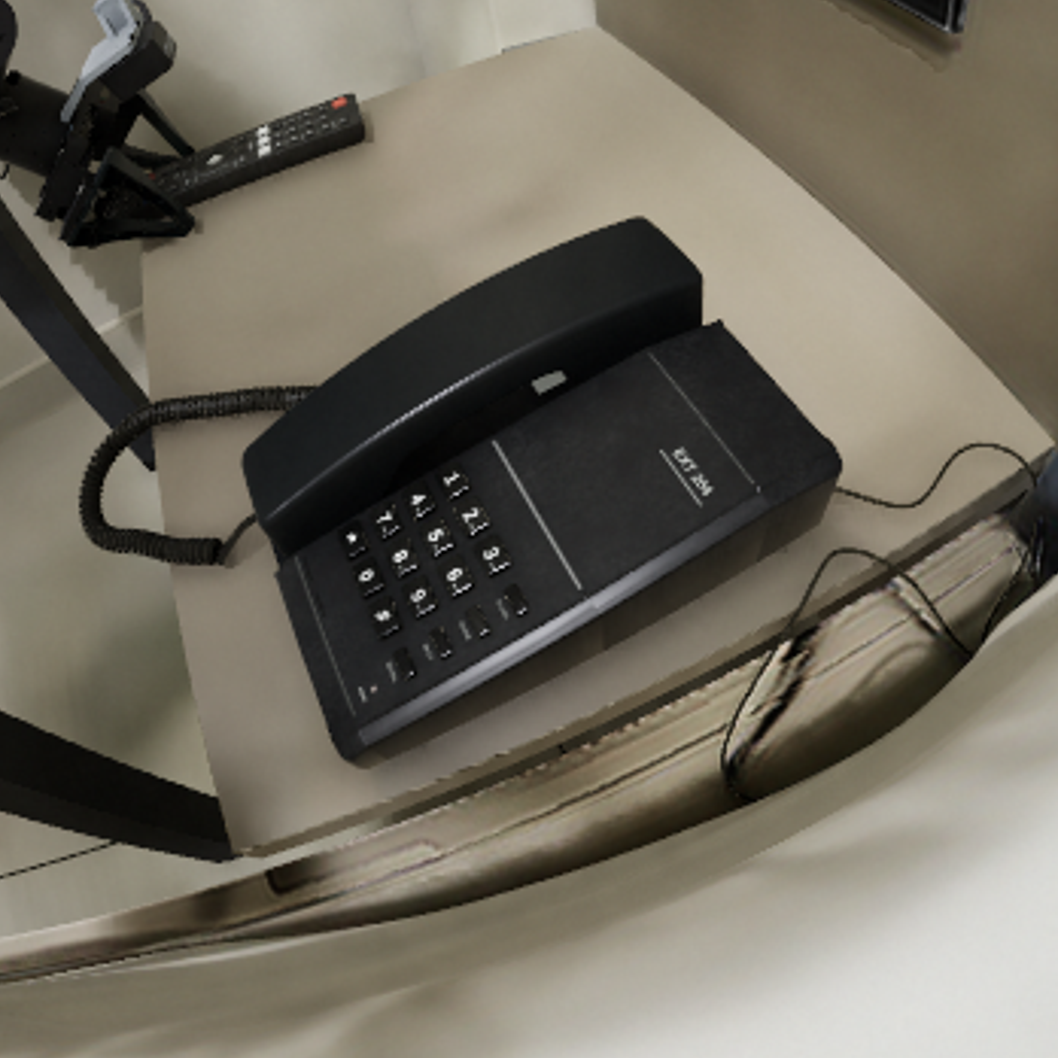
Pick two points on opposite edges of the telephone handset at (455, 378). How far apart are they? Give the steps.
Physical size ≈ 18.6 cm
Opposite edges: (249, 494), (680, 252)
Apparent size = sqrt((680 - 249)^2 + (494 - 252)^2) = 494 px
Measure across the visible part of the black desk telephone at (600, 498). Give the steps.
Physical size ≈ 19.3 cm
Opposite edges: (304, 660), (787, 397)
Apparent size = sqrt((787 - 304)^2 + (660 - 397)^2) = 550 px
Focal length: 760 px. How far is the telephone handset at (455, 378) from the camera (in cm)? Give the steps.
Depth = focal length * physical size / apparent size = 760 * 18.6 / 494 = 28.6 cm
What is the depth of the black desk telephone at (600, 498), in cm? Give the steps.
Depth = focal length * physical size / apparent size = 760 * 19.3 / 550 = 26.7 cm
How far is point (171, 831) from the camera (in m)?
0.440
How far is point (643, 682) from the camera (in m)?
0.258
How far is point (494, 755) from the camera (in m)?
0.250
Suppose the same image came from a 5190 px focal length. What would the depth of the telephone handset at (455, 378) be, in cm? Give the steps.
Depth = focal length * physical size / apparent size = 5190 * 18.6 / 494 = 195.4 cm
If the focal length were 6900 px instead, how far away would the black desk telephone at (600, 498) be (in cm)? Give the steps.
Depth = focal length * physical size / apparent size = 6900 * 19.3 / 550 = 242.1 cm
